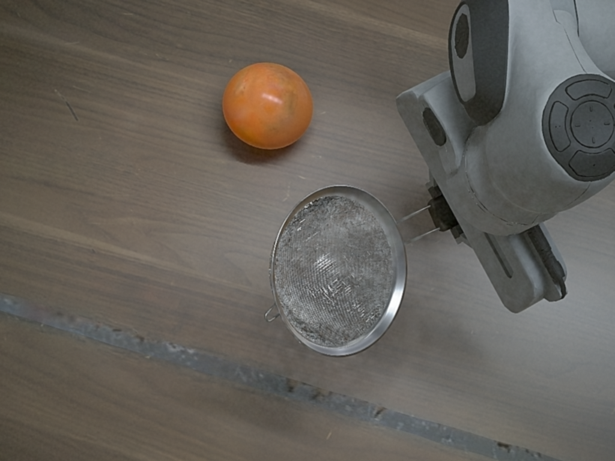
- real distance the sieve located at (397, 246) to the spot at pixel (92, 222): 0.31 metres
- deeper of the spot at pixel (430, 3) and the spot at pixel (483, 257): The spot at pixel (430, 3)
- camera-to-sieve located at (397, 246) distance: 1.33 metres
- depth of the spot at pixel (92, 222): 1.46 metres
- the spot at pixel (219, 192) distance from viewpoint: 1.46 metres
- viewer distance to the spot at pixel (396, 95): 1.48 metres
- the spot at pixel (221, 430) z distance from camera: 1.41 metres
